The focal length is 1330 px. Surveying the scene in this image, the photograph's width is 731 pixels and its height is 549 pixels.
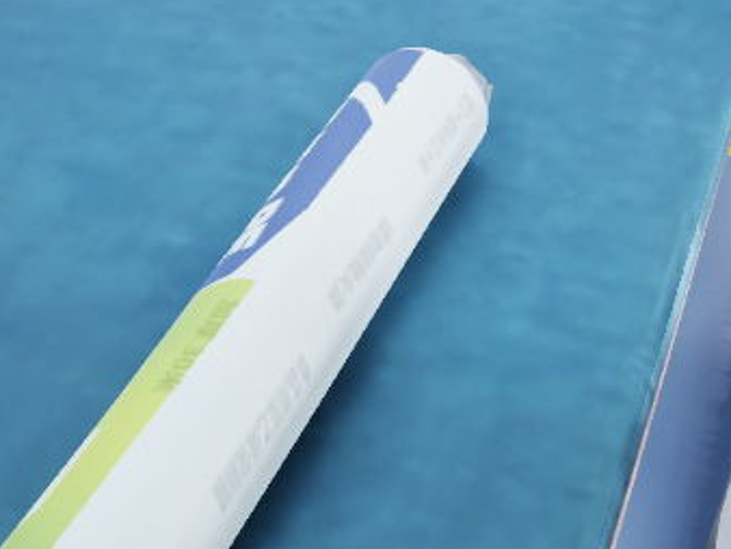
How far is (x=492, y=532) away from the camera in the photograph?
0.296m

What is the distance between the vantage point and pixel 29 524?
26.0 cm

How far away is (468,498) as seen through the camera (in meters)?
0.302

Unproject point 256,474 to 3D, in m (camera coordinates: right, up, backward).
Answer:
(-0.022, -0.041, -0.279)

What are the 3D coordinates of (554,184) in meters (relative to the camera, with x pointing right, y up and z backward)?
(0.053, 0.025, -0.372)

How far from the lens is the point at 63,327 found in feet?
1.106

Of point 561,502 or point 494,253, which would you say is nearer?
point 561,502

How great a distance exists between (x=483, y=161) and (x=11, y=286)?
5.23 inches

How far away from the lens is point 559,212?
36.4 centimetres

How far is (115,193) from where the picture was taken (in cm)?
37.0

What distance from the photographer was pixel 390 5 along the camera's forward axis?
42.9 cm

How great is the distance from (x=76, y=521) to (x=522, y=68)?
21.4 cm

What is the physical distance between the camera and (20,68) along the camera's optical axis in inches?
16.02

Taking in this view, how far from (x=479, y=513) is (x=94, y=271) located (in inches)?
4.76

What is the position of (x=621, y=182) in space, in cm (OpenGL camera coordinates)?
(7.3, 2.6, -37.2)

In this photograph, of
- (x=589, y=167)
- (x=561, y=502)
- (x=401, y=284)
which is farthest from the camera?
(x=589, y=167)

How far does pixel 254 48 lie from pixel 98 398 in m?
0.139

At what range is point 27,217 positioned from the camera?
36.3 centimetres

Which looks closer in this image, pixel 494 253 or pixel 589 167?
pixel 494 253

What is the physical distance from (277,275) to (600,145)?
12.8cm

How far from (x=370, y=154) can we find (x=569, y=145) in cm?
8.2

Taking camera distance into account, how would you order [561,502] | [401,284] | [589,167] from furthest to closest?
[589,167] → [401,284] → [561,502]
